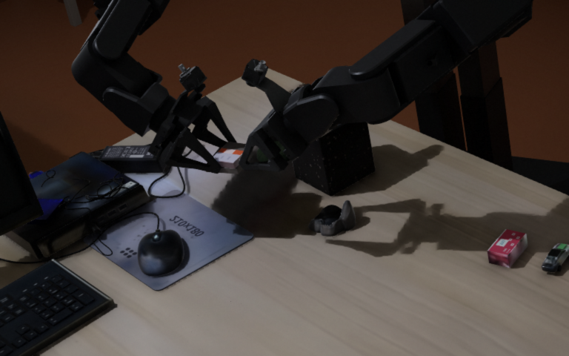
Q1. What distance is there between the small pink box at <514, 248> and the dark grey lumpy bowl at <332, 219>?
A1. 0.3 meters.

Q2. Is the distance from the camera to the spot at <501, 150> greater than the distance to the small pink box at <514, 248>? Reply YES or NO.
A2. YES.

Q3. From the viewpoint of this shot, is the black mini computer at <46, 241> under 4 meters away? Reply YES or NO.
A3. YES.

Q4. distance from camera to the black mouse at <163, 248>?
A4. 2.1 meters.

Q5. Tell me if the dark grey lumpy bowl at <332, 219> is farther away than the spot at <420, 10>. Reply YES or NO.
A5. NO.

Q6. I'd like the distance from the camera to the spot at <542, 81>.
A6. 3.8 meters.

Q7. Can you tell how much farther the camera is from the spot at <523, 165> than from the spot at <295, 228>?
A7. 0.9 meters.

